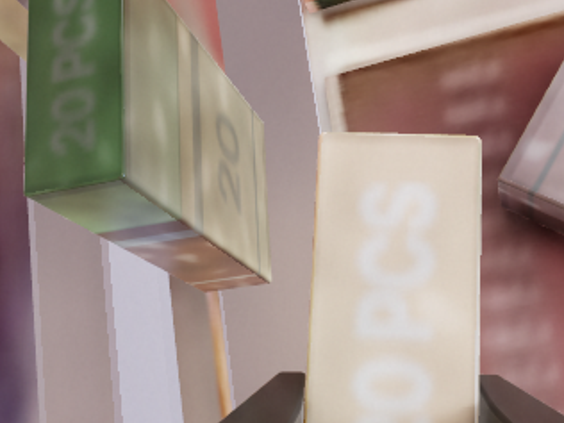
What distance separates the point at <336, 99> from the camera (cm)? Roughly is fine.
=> 26
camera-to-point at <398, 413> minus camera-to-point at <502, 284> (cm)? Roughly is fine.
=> -12
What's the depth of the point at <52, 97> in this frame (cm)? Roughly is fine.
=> 16
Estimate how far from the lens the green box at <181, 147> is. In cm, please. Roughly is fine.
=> 18
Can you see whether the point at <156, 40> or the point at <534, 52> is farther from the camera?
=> point at <534, 52>
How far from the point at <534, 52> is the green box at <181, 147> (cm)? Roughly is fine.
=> 13
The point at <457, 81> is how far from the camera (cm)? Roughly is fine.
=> 25
